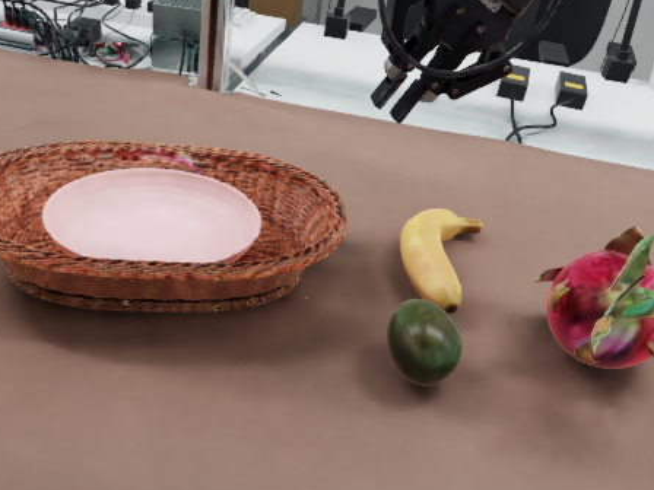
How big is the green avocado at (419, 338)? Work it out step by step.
Actual size ≈ 6.7 cm
Edges: (392, 312), (452, 371)
Size in pixels = sqrt((452 - 392)^2 + (371 - 312)^2) = 84 px
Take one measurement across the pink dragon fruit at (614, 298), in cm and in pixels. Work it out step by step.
Actual size ≈ 9.8 cm
Edges: (587, 254), (652, 357)
Size in pixels = sqrt((652 - 587)^2 + (357 - 254)^2) = 122 px
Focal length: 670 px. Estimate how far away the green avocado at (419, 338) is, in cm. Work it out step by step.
Distance from the camera = focal length * actual size / size in pixels = 670 * 6.7 / 84 = 53.4 cm
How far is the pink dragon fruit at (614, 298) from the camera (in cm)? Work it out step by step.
Distance from the camera = focal length * actual size / size in pixels = 670 * 9.8 / 122 = 53.8 cm
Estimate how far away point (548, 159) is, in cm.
103.0
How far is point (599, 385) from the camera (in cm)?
57.5
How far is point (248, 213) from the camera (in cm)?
67.1
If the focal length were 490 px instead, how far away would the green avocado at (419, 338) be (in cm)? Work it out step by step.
Distance from the camera = focal length * actual size / size in pixels = 490 * 6.7 / 84 = 39.1 cm
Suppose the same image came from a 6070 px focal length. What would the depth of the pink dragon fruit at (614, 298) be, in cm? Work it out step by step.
Distance from the camera = focal length * actual size / size in pixels = 6070 * 9.8 / 122 = 487.6 cm
